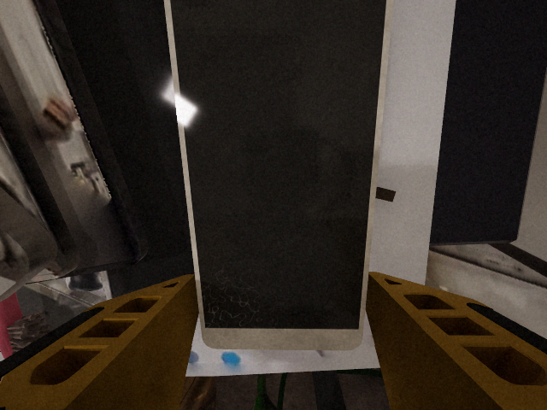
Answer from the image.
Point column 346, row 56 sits 68 mm from the camera.
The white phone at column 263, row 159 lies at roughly 76 mm from the camera.
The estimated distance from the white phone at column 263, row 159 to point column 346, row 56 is 43 mm.
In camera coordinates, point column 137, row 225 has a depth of 82 mm.
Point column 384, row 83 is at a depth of 69 mm.
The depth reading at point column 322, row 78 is 69 mm.
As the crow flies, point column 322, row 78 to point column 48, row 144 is 100 mm.
